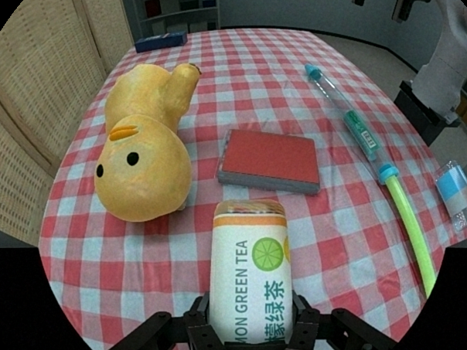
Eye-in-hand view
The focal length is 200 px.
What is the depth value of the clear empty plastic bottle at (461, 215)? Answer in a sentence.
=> The picture puts the clear empty plastic bottle at (461, 215) at a depth of 0.163 m.
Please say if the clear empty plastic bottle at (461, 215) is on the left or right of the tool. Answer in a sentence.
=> Relative to the gripper, the clear empty plastic bottle at (461, 215) is on the right.
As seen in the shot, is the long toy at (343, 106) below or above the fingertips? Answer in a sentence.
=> The long toy at (343, 106) appears above the fingertips in the shot.
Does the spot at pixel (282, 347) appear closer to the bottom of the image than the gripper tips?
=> Yes.
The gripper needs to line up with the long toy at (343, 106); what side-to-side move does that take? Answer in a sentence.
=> For the fingers to line up with the long toy at (343, 106), the hand should shift 0.160 m to the right.
